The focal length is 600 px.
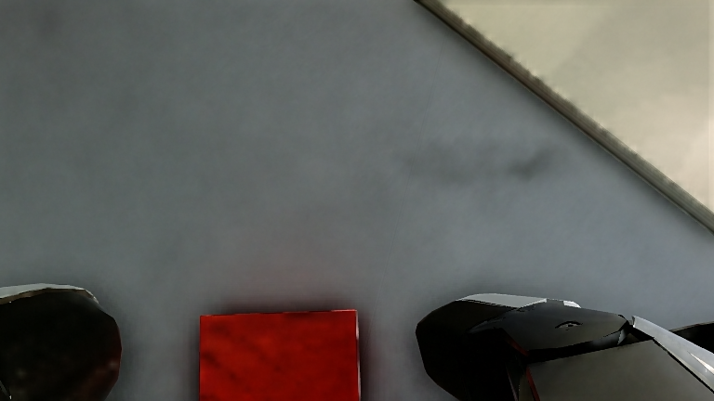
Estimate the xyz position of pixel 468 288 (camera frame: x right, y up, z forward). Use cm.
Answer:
(2.5, -2.0, 13.8)

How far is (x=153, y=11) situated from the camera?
154mm

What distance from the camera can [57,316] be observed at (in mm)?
104

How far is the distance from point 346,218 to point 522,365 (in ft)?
0.219

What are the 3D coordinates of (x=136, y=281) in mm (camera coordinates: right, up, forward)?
(-52, -19, 141)

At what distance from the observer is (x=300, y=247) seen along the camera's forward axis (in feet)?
0.463

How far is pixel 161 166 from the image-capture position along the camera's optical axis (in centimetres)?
14.6

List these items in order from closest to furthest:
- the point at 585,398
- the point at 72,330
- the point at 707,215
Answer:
the point at 585,398, the point at 72,330, the point at 707,215

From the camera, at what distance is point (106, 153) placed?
0.147 meters

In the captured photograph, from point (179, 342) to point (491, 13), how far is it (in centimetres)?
10.5

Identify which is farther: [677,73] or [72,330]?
[677,73]

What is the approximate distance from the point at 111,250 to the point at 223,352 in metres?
0.042

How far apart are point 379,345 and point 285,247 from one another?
0.031 meters

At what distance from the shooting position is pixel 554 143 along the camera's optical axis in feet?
0.473

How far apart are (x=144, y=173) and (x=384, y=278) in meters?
0.063

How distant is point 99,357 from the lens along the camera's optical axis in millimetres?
108

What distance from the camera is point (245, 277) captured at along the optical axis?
0.460 feet

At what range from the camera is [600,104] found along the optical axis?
0.137 meters

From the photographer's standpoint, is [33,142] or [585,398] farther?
[33,142]

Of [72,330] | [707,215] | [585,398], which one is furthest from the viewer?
[707,215]

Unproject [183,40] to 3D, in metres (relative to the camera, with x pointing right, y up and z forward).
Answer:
(-0.044, 0.040, 0.152)

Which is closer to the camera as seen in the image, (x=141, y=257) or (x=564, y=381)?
(x=564, y=381)

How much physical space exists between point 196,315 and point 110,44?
72mm
